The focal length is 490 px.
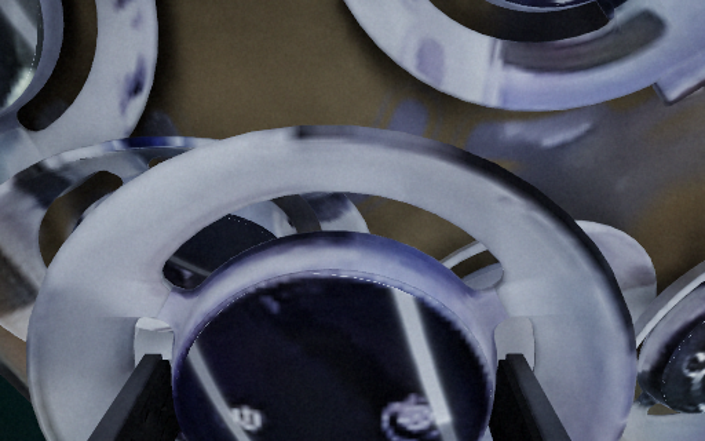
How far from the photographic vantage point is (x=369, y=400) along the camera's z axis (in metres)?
0.112

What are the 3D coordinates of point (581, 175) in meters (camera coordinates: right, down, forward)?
(0.094, -0.018, 0.202)

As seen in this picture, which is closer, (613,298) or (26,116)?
(613,298)

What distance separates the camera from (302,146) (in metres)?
0.088

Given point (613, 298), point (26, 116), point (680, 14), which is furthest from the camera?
point (26, 116)

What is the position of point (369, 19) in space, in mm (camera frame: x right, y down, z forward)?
(5, -60, 147)

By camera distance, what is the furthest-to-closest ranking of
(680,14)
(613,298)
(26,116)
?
1. (26,116)
2. (680,14)
3. (613,298)

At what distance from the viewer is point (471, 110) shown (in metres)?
0.184

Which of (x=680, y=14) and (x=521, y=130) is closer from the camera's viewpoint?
(x=680, y=14)

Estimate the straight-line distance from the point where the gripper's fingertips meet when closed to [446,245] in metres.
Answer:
0.107

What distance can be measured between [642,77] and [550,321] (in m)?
0.086

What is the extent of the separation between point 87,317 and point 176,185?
0.042 m

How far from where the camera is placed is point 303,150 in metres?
0.090

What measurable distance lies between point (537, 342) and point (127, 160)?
12.3cm

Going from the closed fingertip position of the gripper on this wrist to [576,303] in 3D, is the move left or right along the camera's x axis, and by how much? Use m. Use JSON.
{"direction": "right", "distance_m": 0.053}

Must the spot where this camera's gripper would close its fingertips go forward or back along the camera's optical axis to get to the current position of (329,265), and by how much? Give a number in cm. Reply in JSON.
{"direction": "back", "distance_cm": 2.3}

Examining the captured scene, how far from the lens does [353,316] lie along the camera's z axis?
104mm

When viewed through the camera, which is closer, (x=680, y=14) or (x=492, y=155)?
(x=680, y=14)

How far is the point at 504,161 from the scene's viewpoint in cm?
19.6

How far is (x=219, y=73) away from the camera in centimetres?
17.1

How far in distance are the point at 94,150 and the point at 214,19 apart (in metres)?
0.062

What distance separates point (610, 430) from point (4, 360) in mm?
257

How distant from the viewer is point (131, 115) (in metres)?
0.161

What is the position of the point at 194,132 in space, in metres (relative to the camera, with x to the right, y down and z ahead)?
(-0.058, -0.032, 0.182)

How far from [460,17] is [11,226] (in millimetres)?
159

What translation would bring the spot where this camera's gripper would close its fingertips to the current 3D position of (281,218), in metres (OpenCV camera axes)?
(-0.021, -0.044, 0.054)

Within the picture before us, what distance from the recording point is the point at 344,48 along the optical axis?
0.169 meters
